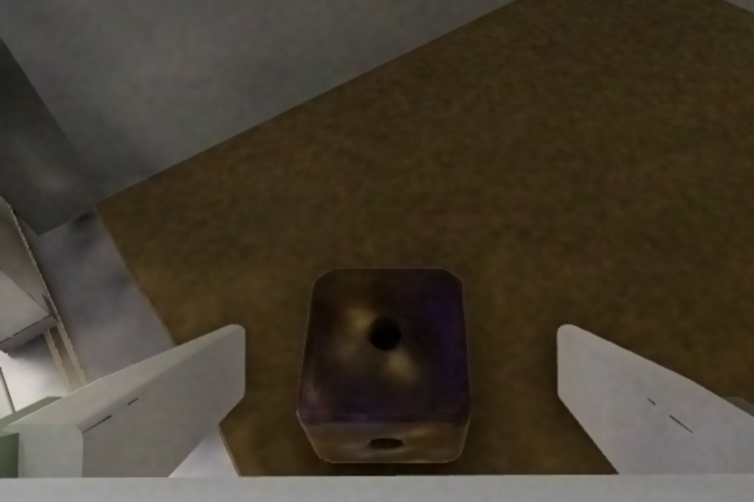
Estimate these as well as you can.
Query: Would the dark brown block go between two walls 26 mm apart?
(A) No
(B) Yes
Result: A
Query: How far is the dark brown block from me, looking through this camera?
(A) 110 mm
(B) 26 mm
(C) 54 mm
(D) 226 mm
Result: A
